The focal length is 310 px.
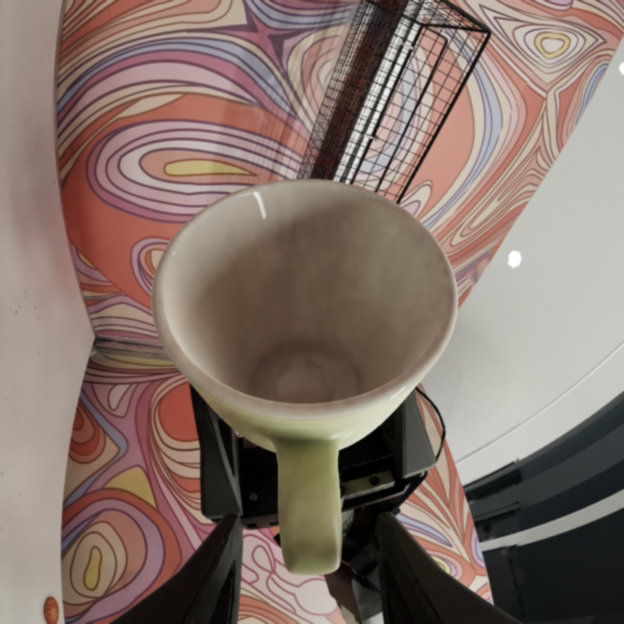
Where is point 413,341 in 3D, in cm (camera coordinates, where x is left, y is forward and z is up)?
(-3.4, 10.1, -1.0)

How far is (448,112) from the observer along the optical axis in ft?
0.778

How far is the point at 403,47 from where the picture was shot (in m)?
0.294

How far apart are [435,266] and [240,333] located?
0.093 m

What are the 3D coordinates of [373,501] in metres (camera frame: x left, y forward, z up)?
(-0.035, 0.154, -0.108)

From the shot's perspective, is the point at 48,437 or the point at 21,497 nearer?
the point at 21,497

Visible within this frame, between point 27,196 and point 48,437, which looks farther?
point 48,437

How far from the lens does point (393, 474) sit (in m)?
0.166

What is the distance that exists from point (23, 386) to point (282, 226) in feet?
1.472

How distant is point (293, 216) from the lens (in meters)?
0.114

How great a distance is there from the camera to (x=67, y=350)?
45.0cm

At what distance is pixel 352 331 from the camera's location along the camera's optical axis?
153 mm

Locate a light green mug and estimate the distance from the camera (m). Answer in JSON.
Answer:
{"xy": [257, 315], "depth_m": 0.148}

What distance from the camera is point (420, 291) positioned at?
0.319ft

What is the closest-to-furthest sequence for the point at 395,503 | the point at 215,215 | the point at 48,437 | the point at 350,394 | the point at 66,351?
the point at 215,215, the point at 350,394, the point at 395,503, the point at 48,437, the point at 66,351

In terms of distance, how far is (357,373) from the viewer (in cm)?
15.8

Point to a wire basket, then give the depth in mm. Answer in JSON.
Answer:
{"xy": [484, 28], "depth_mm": 170}

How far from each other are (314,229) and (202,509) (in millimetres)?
138

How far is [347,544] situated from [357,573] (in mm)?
30
